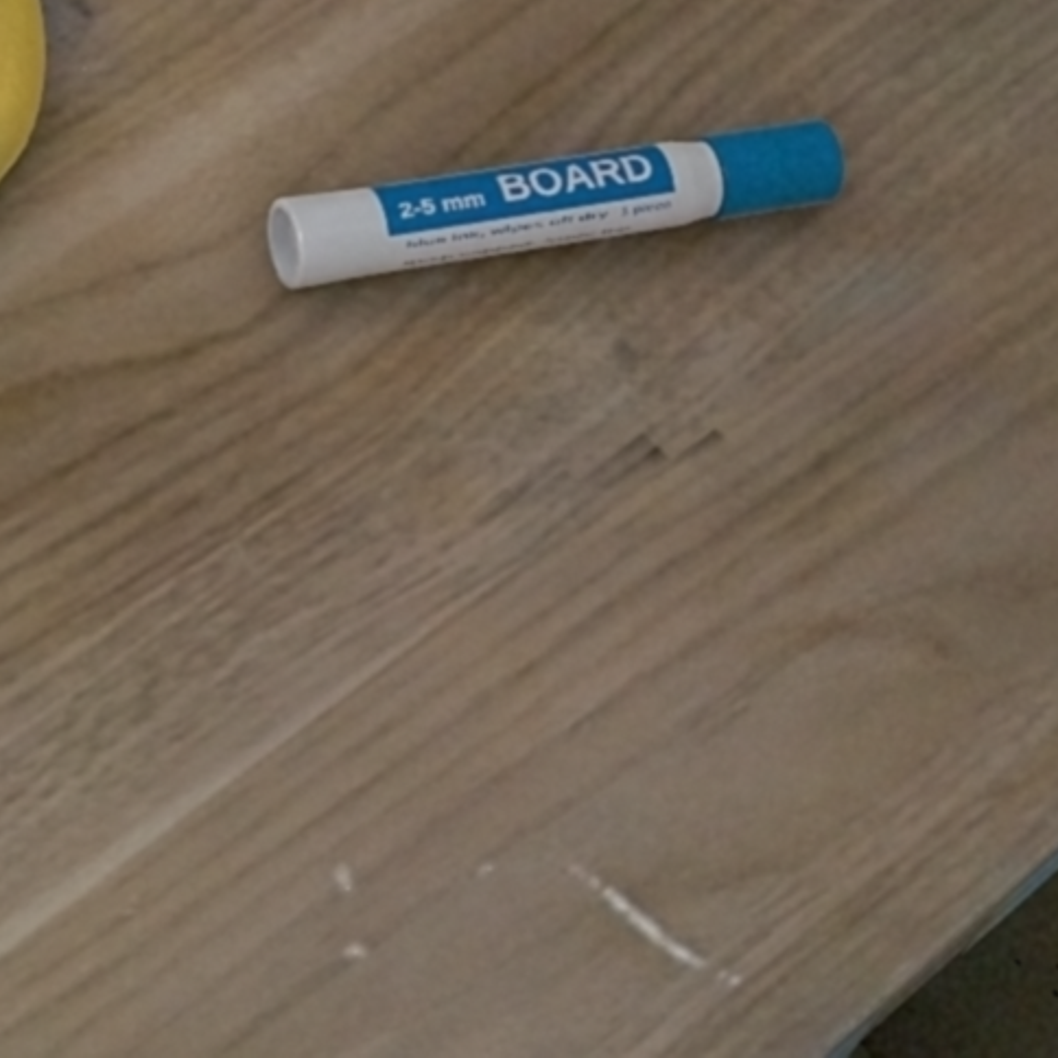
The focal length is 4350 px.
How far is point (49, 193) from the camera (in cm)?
86.3
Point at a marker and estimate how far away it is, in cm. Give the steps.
Pixel: (412, 219)
Opposite edges: (269, 246), (720, 180)
Size in the image = √((720 − 269)² + (246 − 180)²) = 456 px
Physical size ≈ 9.4 cm
Distance from the camera = focal length × physical size ÷ size in the image = 4350 × 9.4 ÷ 456 = 89.7 cm
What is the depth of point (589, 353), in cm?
87.1
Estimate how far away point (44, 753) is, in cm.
79.2
